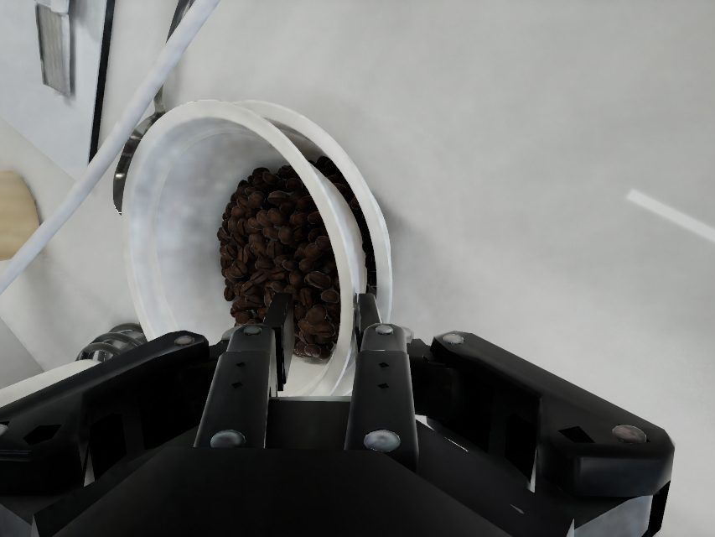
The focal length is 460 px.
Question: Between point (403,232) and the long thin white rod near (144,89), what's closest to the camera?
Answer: the long thin white rod near (144,89)

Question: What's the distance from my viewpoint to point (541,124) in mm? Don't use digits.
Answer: one hundred ninety-four millimetres

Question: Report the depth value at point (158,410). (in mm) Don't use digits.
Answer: one hundred twenty-two millimetres

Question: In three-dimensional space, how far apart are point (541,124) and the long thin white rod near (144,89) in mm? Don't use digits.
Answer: one hundred seventy-four millimetres

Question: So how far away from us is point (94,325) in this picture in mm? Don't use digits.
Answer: four hundred thirty-one millimetres

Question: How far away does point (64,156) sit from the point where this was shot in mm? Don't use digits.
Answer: three hundred eighty-four millimetres

